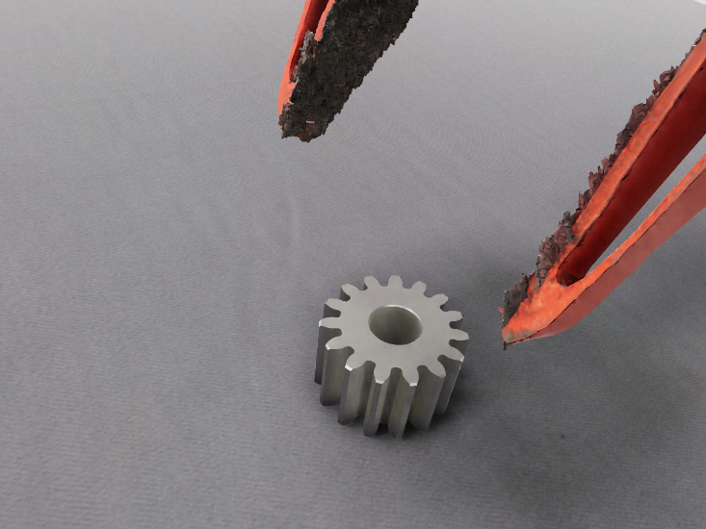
The distance between the lens and the planetary gear at column 417, row 346 is 14.9 cm.
For the planetary gear at column 417, row 346, the width is 4.0 cm.
